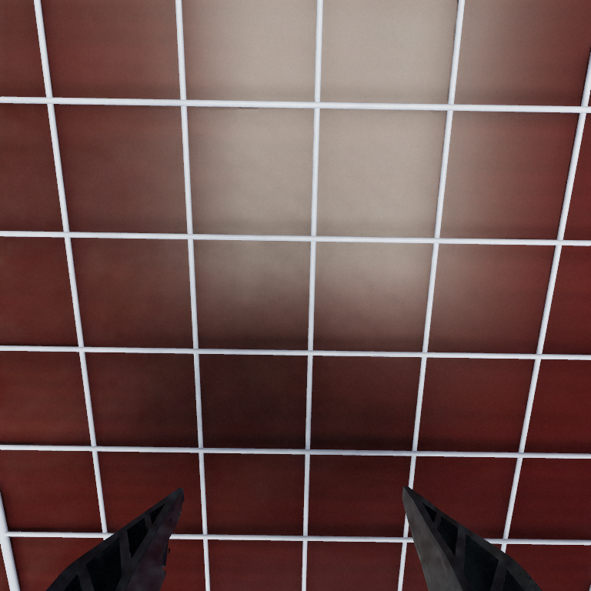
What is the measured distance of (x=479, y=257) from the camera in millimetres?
198

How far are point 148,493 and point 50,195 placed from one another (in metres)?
0.145

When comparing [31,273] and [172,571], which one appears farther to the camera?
[172,571]

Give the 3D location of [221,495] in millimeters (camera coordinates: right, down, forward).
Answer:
(-36, 97, 233)

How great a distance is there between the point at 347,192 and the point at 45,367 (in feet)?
0.498

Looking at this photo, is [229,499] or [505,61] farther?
[229,499]

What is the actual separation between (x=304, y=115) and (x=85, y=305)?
120 millimetres

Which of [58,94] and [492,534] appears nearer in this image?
[58,94]

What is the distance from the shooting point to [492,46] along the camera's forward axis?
0.572 feet

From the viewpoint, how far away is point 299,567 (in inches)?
9.71

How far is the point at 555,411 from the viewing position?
0.219m

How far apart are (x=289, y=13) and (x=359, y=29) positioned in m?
0.026

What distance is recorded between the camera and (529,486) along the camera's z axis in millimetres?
231

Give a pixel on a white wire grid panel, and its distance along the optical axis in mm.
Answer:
[42, 43], 172 mm

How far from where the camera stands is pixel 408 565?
246 millimetres

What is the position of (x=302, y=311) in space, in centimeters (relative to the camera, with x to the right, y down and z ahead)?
(0.3, 0.7, 20.5)

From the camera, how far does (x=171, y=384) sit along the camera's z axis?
0.707 feet

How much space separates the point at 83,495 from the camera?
0.234 m
